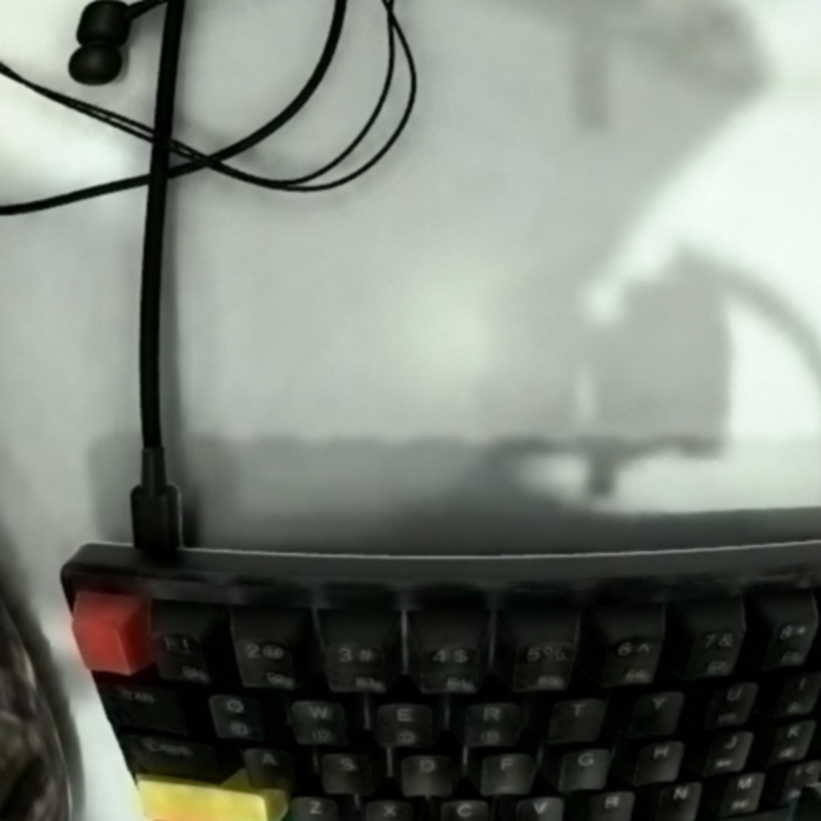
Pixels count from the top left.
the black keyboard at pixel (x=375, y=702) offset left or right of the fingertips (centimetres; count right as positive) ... -0.7
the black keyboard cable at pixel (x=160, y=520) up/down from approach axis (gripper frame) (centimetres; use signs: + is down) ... -1.5
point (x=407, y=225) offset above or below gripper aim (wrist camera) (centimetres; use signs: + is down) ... -8.1
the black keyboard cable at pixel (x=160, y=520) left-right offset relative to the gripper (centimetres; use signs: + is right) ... -5.6
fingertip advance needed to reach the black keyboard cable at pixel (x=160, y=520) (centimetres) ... 7.6
